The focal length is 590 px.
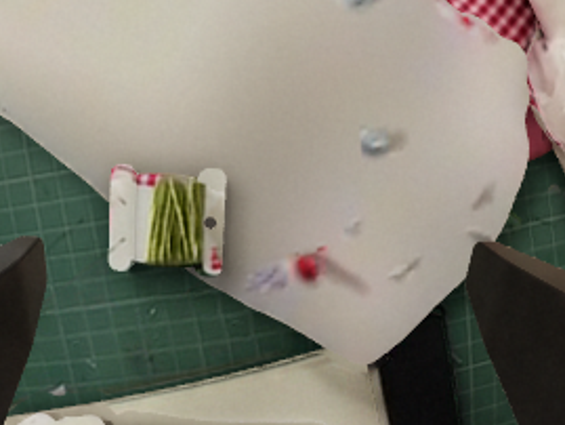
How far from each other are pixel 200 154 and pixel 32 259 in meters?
0.11

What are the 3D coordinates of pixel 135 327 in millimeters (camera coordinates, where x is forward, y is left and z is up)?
(209, 53, -42)

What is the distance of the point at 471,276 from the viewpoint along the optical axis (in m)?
0.12

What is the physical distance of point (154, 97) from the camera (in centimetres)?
19.5

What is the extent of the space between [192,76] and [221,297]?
0.258ft

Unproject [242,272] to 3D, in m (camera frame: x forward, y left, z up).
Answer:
(0.206, 0.014, -0.021)

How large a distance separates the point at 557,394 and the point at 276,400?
0.458 feet

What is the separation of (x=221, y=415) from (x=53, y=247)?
0.288 ft

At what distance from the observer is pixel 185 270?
208 millimetres

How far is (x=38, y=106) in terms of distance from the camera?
0.19m

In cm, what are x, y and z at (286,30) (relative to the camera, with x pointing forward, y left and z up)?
(19.5, -0.2, 6.2)

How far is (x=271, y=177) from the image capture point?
20.2cm

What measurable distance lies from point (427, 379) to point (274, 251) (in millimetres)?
78

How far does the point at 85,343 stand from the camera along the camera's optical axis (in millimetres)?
208

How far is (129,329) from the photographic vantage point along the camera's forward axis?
0.21 metres

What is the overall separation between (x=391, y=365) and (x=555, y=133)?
101mm

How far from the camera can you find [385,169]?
0.667 feet

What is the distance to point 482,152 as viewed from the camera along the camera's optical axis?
0.20m
